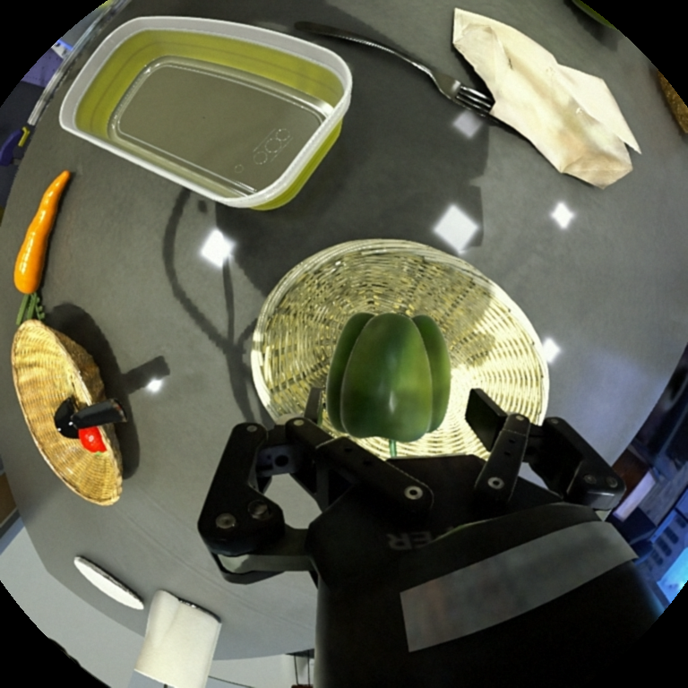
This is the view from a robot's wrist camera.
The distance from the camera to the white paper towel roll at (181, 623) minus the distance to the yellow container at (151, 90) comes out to 6.7 in.
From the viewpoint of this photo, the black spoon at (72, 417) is 7.1 in away.
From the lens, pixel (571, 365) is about 9.1 in away.
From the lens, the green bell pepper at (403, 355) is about 5.8 in away.
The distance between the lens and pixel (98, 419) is 6.8 in.
